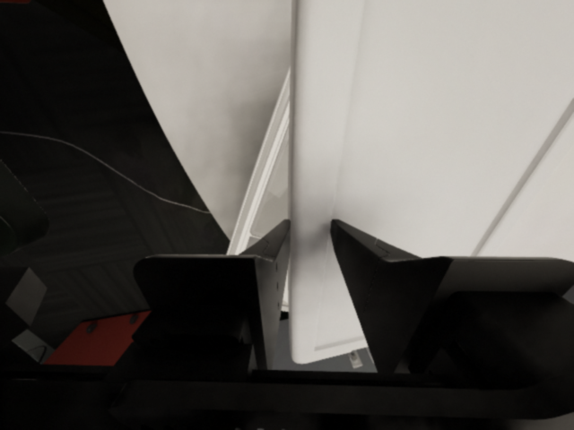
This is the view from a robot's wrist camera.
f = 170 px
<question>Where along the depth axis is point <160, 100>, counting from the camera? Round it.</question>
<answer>18cm</answer>
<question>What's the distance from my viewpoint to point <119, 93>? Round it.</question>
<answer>72cm</answer>
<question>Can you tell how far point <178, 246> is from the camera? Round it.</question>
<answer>107cm</answer>
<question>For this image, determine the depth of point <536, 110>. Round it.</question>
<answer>10cm</answer>
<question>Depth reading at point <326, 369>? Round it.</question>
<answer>108cm</answer>
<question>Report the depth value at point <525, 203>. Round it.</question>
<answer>14cm</answer>
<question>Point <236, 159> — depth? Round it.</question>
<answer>22cm</answer>
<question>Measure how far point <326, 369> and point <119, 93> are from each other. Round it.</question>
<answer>185cm</answer>
